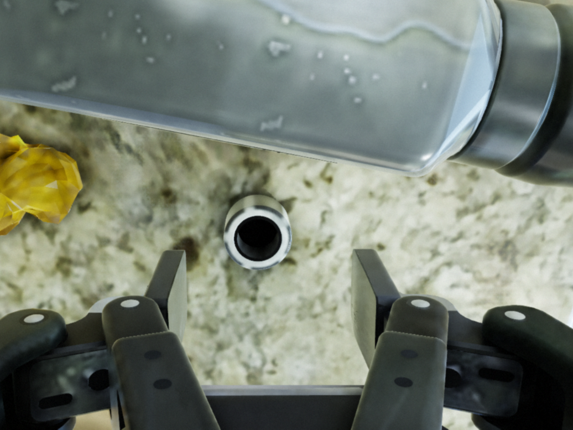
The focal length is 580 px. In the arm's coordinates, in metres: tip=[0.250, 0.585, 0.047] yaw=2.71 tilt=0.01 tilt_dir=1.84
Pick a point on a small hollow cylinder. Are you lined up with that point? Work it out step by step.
Small hollow cylinder: at (256, 233)
Where the gripper would land: (265, 239)
Error right in the picture ≈ -0.003 m
Error up in the picture ≈ 0.002 m
Picture right, in the arm's axes = (cos(yaw), sin(yaw)) = (cos(2.71), sin(2.71)) = (-0.908, 0.418)
Picture up, in the arm's axes = (-sin(yaw), cos(yaw)) = (-0.418, -0.908)
Move = error right × picture right + error up × picture up = -0.003 × (-0.908, 0.418) + 0.002 × (-0.418, -0.908) = (0.002, -0.003) m
New position = tip + move = (0.250, 0.585) + (0.002, -0.003) = (0.252, 0.582) m
Distance to move = √(0.002² + (-0.003)²) = 0.004 m
Lined up (within 0.02 m)? 0.004 < 0.02, so yes
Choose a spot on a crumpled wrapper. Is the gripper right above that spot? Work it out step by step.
Crumpled wrapper: at (55, 176)
Where the gripper would land: (265, 239)
Error right in the picture ≈ -0.070 m
Error up in the picture ≈ 0.025 m
Picture right, in the arm's axes = (cos(yaw), sin(yaw)) = (cos(2.71), sin(2.71)) = (-0.908, 0.418)
Picture up, in the arm's axes = (-sin(yaw), cos(yaw)) = (-0.418, -0.908)
Move = error right × picture right + error up × picture up = -0.070 × (-0.908, 0.418) + 0.025 × (-0.418, -0.908) = (0.053, -0.052) m
New position = tip + move = (0.250, 0.585) + (0.053, -0.052) = (0.303, 0.533) m
Distance to move = √(0.053² + (-0.052)²) = 0.074 m
Lined up (within 0.02 m)? 0.074 ≥ 0.02, so no
